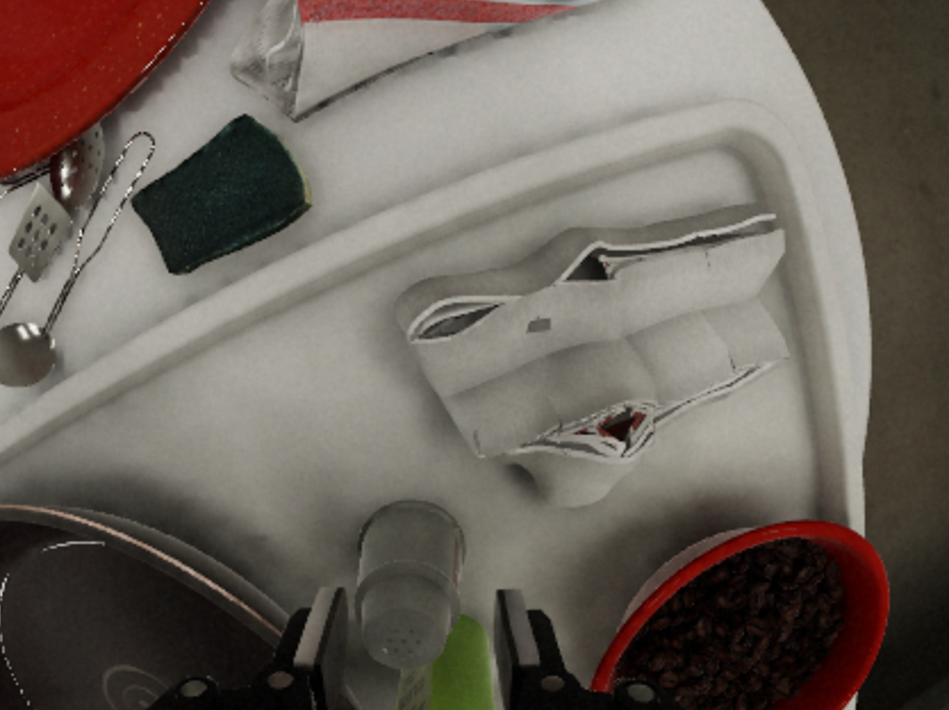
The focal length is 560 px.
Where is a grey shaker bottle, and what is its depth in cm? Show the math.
Position in the image: (417, 560)
Endpoints: (357, 580), (459, 588)
Apparent size = √((459 − 357)² + (588 − 580)²) = 102 px
True size ≈ 3.7 cm
Depth = focal length × true size / apparent size = 560 × 3.7 / 102 = 20.3 cm
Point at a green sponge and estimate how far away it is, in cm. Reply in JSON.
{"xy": [203, 217], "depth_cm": 19.5}
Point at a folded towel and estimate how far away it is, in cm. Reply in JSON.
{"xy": [522, 378], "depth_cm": 19.8}
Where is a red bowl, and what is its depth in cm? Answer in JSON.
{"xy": [847, 665], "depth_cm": 22.2}
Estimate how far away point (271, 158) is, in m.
0.190
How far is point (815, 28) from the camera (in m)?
0.740
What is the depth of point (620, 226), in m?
0.206
